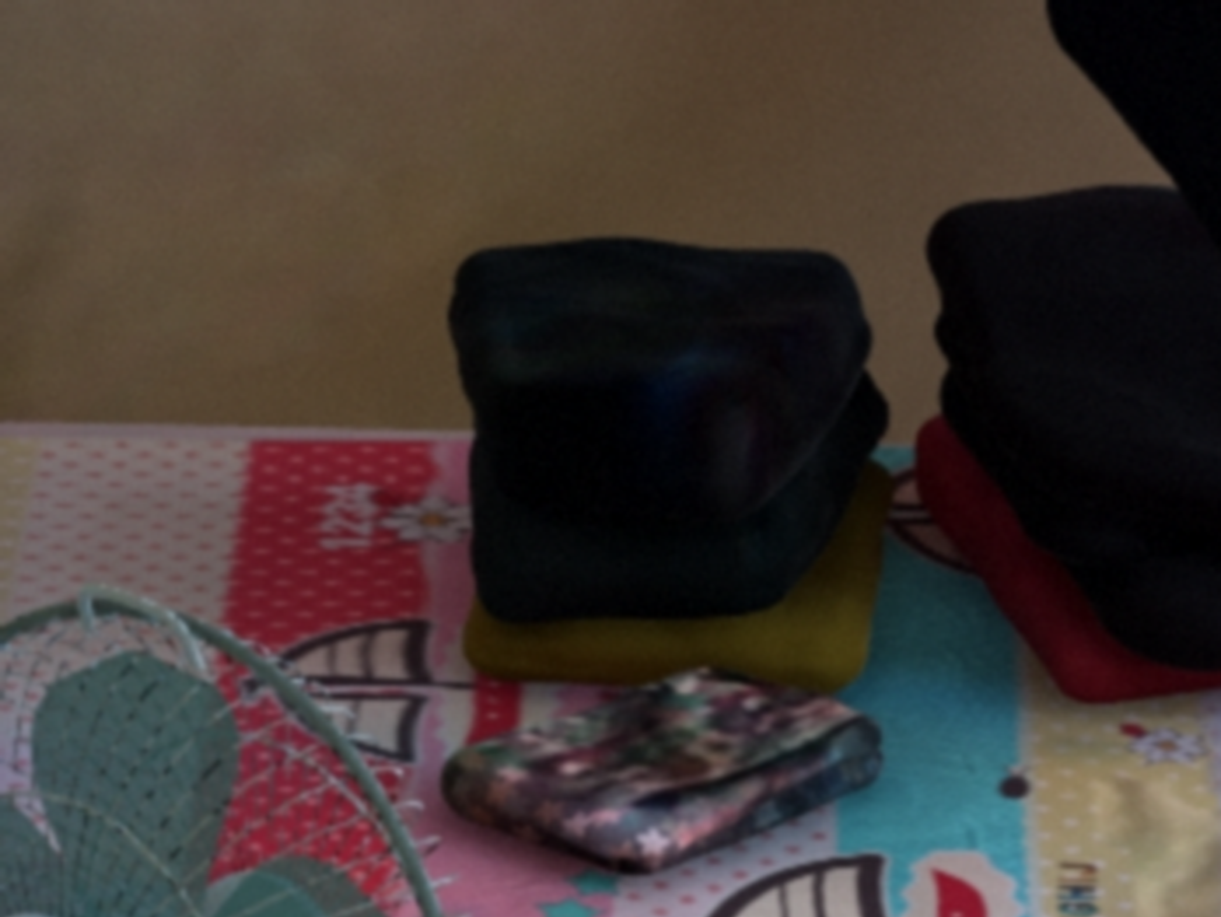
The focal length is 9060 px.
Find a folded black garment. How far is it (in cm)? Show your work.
Pixel: (600, 348)
Edge pixels: (458, 365), (853, 391)
Size in the image = √((853 − 458)² + (391 − 365)²) = 396 px
Actual size ≈ 20.0 cm
Depth = focal length × actual size / size in the image = 9060 × 20.0 / 396 = 457.6 cm
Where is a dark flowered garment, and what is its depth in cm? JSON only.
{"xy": [607, 789], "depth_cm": 427.5}
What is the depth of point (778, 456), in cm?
440.8
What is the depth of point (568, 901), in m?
4.228
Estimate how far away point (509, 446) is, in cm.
441.2
